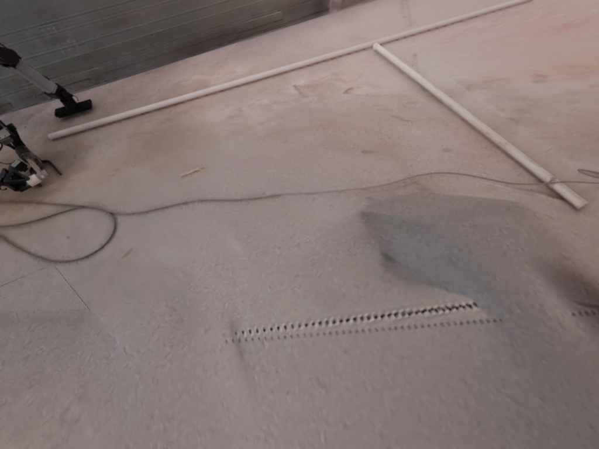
lens-to-point at (480, 221) distance:
3.9 ft
the point at (138, 172) z-depth:
4.7 ft
the long white pipe at pixel (320, 57) observed depth:
6.1 ft
extra depth of the point at (198, 4) over the point at (141, 223):
2.6 ft
the point at (208, 428) camera range:
2.8 ft
camera depth of the point at (83, 129):
5.3 ft
the point at (307, 76) camera depth:
5.9 ft
the long white pipe at pixel (320, 57) ↔ the point at (307, 76) distance:
0.6 ft
